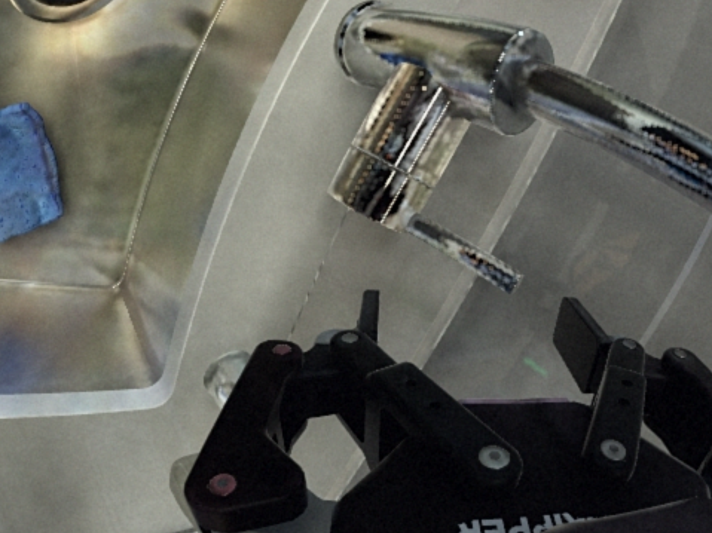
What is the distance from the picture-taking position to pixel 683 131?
4.15 inches

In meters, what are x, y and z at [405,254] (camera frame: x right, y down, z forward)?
(0.030, -0.007, 0.254)

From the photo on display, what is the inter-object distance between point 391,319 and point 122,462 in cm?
23.8

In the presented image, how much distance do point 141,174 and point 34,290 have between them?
0.147 m

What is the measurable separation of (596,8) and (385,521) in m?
0.262

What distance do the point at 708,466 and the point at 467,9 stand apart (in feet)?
0.926

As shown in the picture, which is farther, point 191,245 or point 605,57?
point 191,245

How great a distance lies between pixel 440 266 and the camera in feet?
0.775

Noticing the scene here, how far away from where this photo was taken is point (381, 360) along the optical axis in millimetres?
105

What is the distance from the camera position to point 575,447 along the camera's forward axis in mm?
75

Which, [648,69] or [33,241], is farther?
[33,241]

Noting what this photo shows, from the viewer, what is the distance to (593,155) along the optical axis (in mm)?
196

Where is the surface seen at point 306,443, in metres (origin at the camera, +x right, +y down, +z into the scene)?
(-0.039, 0.135, 0.299)

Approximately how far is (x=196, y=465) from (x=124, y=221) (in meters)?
0.345

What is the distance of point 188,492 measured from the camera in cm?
6.4

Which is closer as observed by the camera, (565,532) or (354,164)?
(565,532)

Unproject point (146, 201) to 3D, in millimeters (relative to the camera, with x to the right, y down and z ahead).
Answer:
(-193, -62, 350)

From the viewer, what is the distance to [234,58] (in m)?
0.265

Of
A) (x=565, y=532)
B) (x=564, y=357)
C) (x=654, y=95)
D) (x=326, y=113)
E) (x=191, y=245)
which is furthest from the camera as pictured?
(x=191, y=245)

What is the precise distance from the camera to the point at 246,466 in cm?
7.1

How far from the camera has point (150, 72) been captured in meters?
0.297

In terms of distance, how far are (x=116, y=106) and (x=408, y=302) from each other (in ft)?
0.934

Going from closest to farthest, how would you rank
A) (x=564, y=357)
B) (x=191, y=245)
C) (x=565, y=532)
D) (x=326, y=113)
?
(x=565, y=532), (x=564, y=357), (x=326, y=113), (x=191, y=245)
